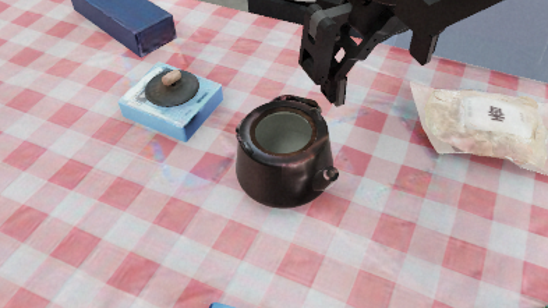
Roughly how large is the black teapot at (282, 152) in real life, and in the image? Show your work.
True span ≈ 10.2 cm
Edge pixels: (270, 101), (295, 207)
Span in the image = √((295 - 270)² + (207 - 101)²) = 109 px
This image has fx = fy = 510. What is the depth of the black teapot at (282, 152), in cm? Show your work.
Depth = focal length × true span / span in the image = 510 × 10.2 / 109 = 47.7 cm
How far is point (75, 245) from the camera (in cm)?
44.9
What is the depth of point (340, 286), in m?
0.420
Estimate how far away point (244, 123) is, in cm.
47.1
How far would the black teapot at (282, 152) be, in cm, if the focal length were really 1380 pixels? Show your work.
Depth = focal length × true span / span in the image = 1380 × 10.2 / 109 = 129.1 cm
